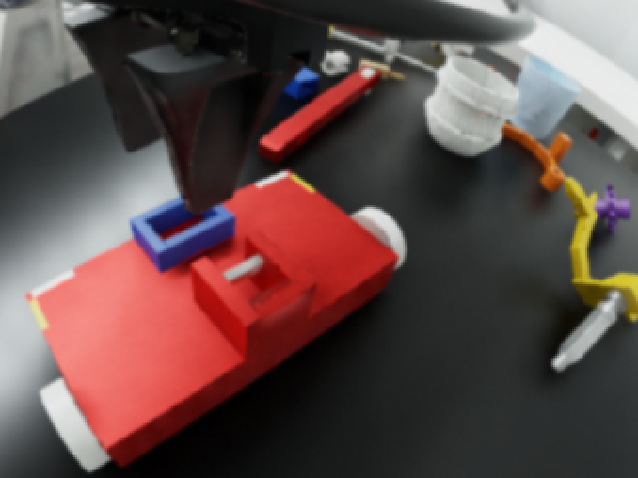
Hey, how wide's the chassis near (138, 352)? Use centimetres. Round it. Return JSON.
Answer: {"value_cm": 10}
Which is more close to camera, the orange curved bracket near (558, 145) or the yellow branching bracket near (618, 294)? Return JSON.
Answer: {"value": "yellow branching bracket"}
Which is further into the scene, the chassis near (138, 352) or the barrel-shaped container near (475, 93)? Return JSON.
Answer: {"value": "barrel-shaped container"}
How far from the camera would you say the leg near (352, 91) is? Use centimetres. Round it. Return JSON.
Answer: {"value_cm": 35}
